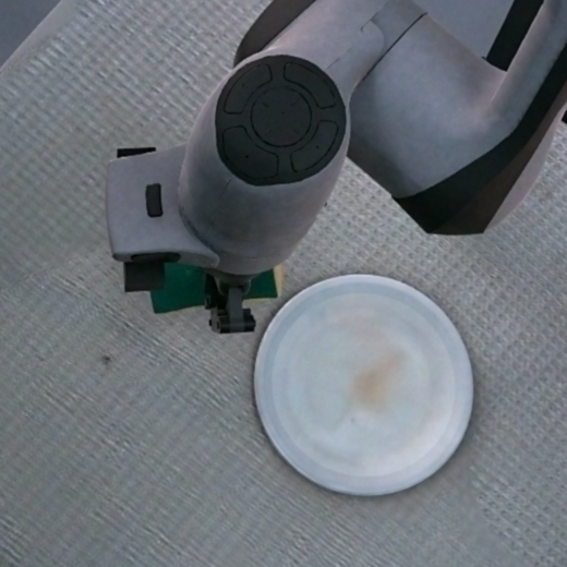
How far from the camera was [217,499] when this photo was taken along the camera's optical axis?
3.414 feet

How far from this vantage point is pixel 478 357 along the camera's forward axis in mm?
1079

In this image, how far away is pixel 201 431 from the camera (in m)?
1.053

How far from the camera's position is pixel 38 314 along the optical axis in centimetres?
106.9

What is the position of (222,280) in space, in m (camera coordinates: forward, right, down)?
(0.890, -0.041, -0.002)

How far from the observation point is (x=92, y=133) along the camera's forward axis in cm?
110.9

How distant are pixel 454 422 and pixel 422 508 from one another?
7.2 centimetres

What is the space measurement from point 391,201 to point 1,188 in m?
0.327

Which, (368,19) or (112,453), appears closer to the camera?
(368,19)

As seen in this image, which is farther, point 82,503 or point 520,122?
point 82,503

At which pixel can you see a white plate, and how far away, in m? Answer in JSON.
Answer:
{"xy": [378, 378], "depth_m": 1.069}

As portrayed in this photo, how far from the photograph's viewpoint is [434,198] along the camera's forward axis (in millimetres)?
746

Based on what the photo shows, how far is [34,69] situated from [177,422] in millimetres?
328

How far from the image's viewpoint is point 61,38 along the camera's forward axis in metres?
1.129

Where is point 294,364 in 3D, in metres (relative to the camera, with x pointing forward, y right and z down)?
(1.068, 0.009, 0.066)

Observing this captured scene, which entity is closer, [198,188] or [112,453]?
[198,188]

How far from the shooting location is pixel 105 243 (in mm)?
1085

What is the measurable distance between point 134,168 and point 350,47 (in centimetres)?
17.6
